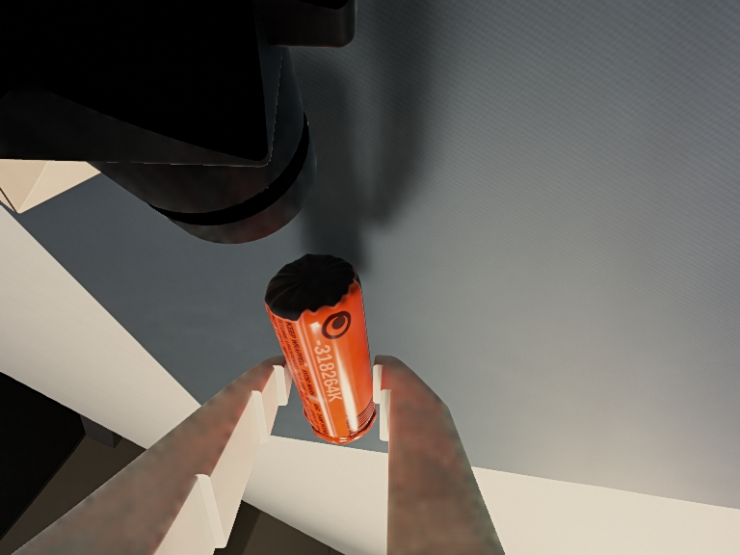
Input: Point [701, 383] or point [307, 492], which one's closer? Reply in plain English.
Output: Point [701, 383] is the nearer one.
Input: How far does point [478, 195] lie from the point of view of this shot? (in cm) Reply in plain English.
Output: It's roughly 8.9 cm from the lens.
Input: camera to point [739, 115] distance pls
(in cm) Reply in plain English.
Output: 6.5 cm.
Input: Estimate the depth separation of point [345, 435] relative to point [621, 91]. (in cm) Reply in plain English.
Output: Point [345, 435] sits 2.3 cm further back.
Input: camera to point [638, 242] distance pls
(in cm) Reply in plain English.
Output: It's 8.6 cm away.
Input: Checking: how far is point [621, 91] from point [307, 492]? (in cm) Reply in plain English.
Output: roughly 35.6 cm
Input: What's the as-the-crow-flies distance from point [739, 115] to point [345, 435]? (in cm) Reply in plain English.
Output: My estimate is 10.8 cm.
